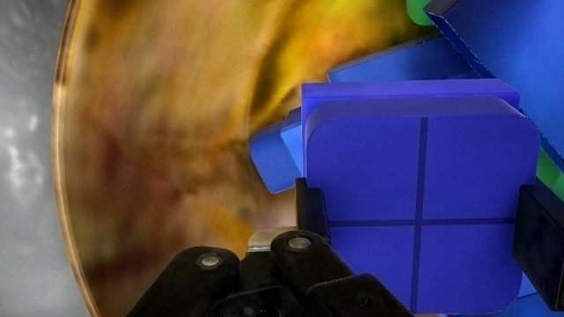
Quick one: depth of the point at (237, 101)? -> About 10.8 in.
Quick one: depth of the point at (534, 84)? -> About 8.5 in.
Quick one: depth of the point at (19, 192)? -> About 12.0 in.
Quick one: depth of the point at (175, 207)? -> About 10.2 in.
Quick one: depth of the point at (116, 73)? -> About 8.3 in.
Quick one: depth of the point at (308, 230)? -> About 5.2 in.
